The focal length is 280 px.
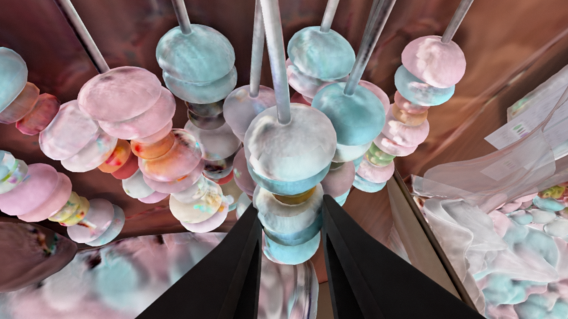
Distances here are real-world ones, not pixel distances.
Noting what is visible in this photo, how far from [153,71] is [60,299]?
0.520 feet

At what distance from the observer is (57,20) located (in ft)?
0.30

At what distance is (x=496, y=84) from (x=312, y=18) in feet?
0.41

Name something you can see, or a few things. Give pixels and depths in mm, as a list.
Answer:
- candy skewer (288,172): 71 mm

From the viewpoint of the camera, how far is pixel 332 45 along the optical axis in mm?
98

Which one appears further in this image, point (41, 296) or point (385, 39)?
point (41, 296)

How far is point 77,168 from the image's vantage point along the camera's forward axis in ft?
0.36

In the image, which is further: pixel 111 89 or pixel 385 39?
pixel 385 39

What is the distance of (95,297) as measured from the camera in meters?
0.17

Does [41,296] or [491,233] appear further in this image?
[491,233]

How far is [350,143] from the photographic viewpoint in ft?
0.31

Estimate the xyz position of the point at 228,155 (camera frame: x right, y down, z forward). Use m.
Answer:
(-0.025, -0.002, 0.122)

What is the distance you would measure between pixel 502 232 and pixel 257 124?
0.35 m

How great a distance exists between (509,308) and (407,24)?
41.7cm

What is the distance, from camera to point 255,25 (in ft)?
0.27

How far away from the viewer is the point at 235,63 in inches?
4.59

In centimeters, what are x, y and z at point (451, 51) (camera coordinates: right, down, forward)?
(6.8, -4.4, 11.2)

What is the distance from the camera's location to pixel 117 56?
4.10 inches
